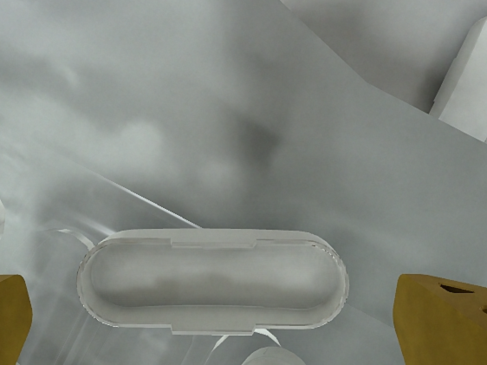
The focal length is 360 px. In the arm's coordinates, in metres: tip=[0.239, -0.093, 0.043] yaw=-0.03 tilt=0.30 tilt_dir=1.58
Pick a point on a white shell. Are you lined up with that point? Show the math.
White shell: at (305, 281)
Going straight down, the gripper lands at: (217, 263)
Gap right in the image ≈ 0.024 m
Gap up in the image ≈ -0.003 m
Image right, in the arm's axes = (cos(yaw), sin(yaw)) = (cos(-0.03), sin(-0.03)) = (1.000, -0.030)
Image up, in the arm's axes = (-sin(yaw), cos(yaw)) = (0.030, 1.000)
Move = gap right * image right + gap up * image up = 0.024 * (1.000, -0.030) + (-0.003) * (0.030, 1.000) = (0.024, -0.004) m
New position = tip + move = (0.239, -0.093) + (0.024, -0.004) = (0.263, -0.097) m
Length of the move = sqrt(0.024^2 + (-0.004)^2) = 0.024 m
Lined up (within 0.02 m)? 0.024 >= 0.02, so no
